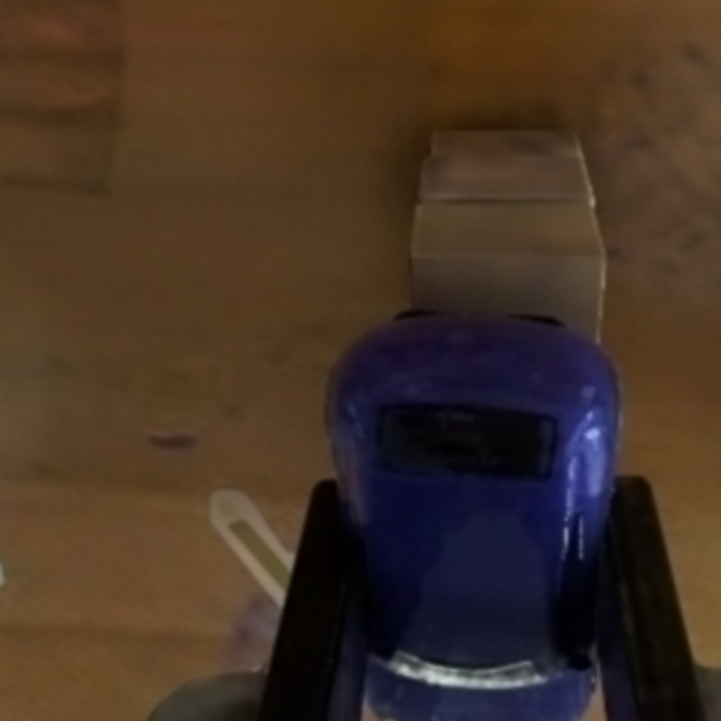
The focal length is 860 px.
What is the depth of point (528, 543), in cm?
9.3
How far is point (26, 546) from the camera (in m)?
0.197
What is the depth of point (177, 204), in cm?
15.4
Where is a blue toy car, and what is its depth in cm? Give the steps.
Pixel: (444, 484)
Edges: (344, 524), (604, 536)
Span in pixels = √((604 − 344)² + (536 − 524)²) = 260 px
True span ≈ 3.0 cm
Distance = focal length × true span ÷ span in pixels = 860 × 3.0 ÷ 260 = 9.9 cm
